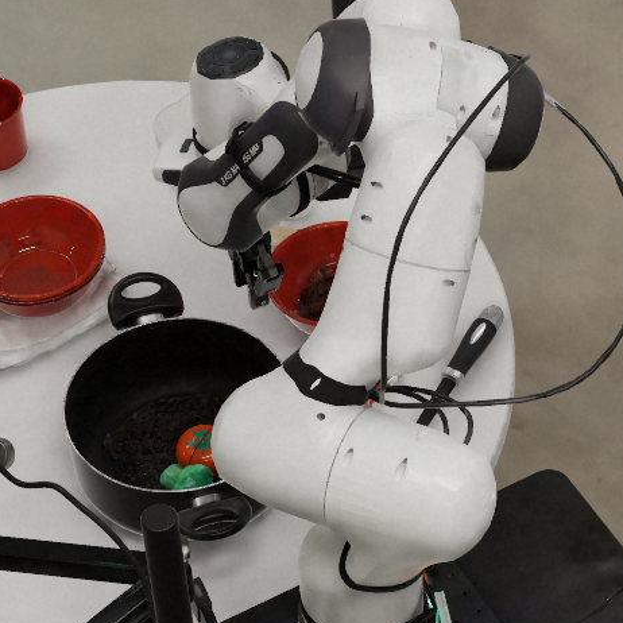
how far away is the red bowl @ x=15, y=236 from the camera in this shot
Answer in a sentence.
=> The picture puts the red bowl @ x=15, y=236 at a depth of 3.58 metres.
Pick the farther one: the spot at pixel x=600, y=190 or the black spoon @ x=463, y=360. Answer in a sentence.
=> Of the spot at pixel x=600, y=190 and the black spoon @ x=463, y=360, the one farther from the camera is the spot at pixel x=600, y=190.
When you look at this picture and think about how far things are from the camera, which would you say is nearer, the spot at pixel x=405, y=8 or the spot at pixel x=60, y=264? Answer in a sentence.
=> From the camera's viewpoint, the closer of the spot at pixel x=405, y=8 and the spot at pixel x=60, y=264 is the spot at pixel x=405, y=8.
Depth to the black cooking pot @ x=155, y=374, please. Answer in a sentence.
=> The black cooking pot @ x=155, y=374 has a depth from the camera of 3.43 metres.
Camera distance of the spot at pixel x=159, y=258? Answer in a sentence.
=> The spot at pixel x=159, y=258 has a depth from the camera of 3.59 metres.
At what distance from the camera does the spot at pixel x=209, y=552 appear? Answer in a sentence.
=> The z-distance from the camera to the spot at pixel x=209, y=552 is 3.29 metres.
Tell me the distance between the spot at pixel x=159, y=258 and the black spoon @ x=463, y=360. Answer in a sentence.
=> The 3D distance between the spot at pixel x=159, y=258 and the black spoon @ x=463, y=360 comes to 0.40 metres.
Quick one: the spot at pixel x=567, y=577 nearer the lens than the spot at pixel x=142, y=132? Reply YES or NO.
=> YES
